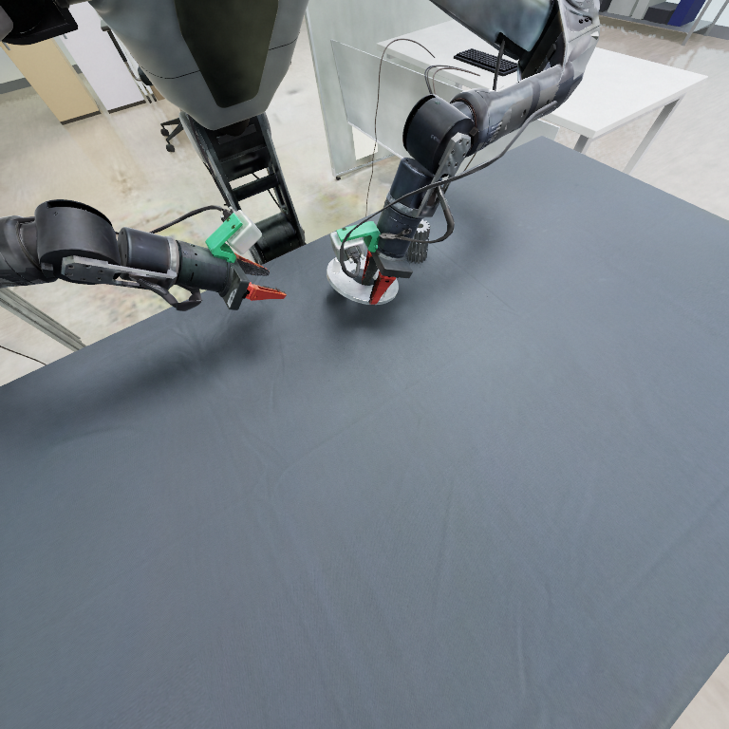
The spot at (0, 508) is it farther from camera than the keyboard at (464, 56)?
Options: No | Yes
No
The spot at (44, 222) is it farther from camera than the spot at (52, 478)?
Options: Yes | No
No
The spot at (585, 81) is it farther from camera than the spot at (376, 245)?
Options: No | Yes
Yes
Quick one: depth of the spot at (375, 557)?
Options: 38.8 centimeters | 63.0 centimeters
38.8 centimeters
